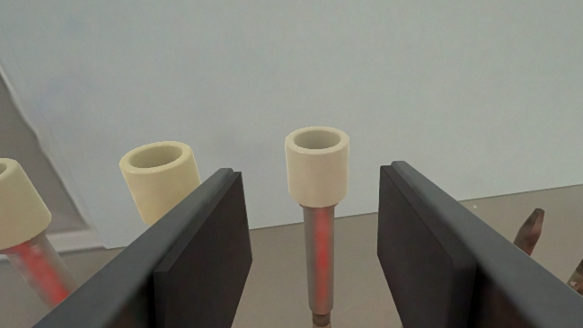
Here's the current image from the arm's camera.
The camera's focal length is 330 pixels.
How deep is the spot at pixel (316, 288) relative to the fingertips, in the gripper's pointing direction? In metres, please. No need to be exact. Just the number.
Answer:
0.03
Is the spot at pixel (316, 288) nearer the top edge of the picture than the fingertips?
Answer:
no
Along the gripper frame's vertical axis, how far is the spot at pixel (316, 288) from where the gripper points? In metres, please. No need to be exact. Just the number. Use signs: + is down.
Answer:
0.05
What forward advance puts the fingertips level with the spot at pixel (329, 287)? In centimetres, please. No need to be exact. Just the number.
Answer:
3
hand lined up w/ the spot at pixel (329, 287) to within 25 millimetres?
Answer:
no
